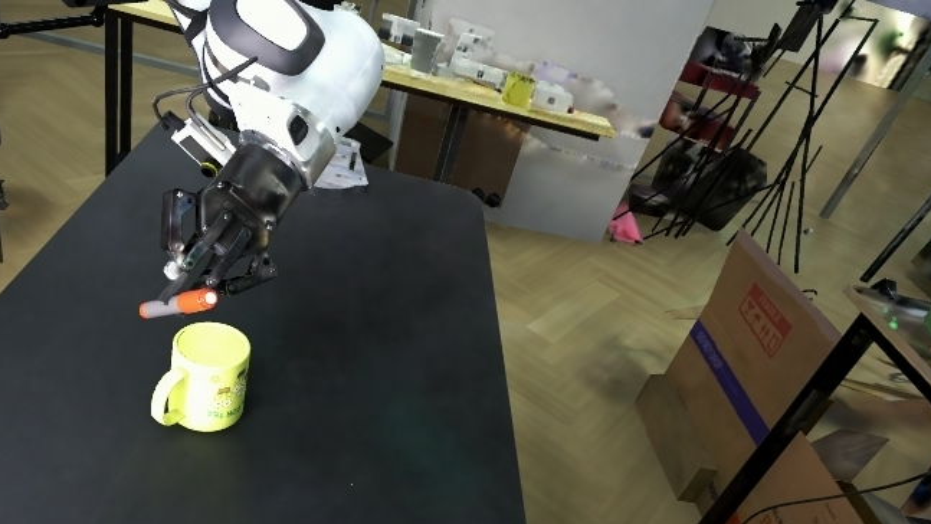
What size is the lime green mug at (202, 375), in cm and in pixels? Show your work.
Physical span ≈ 12.3 cm
Opposite edges: (193, 428), (212, 322)
Span in the image = √((212 - 193)² + (428 - 322)²) = 108 px
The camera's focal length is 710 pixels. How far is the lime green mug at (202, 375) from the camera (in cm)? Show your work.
Depth = focal length × physical span / span in the image = 710 × 12.3 / 108 = 80.9 cm
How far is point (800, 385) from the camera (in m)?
1.706
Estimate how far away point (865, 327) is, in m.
1.507
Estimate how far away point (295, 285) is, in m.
1.096
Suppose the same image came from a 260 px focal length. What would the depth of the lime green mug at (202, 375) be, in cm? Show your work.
Depth = focal length × physical span / span in the image = 260 × 12.3 / 108 = 29.6 cm
